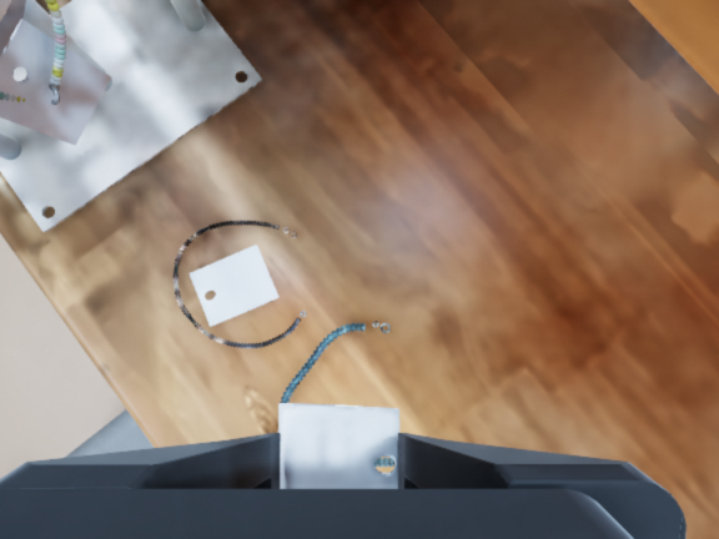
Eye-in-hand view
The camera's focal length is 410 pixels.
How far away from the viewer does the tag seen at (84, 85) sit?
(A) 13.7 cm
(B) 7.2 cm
A
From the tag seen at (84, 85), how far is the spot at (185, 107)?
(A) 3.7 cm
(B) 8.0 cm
B
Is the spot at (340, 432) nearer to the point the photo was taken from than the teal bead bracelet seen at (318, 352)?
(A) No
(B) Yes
B
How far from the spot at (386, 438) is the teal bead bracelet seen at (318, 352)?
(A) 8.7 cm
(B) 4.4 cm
A
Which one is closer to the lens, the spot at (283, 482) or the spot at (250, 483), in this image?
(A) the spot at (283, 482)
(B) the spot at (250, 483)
B
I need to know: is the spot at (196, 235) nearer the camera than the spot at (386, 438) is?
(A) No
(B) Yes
A
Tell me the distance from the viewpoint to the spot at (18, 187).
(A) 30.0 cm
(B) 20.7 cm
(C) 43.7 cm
B
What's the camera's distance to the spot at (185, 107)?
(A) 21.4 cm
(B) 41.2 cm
A
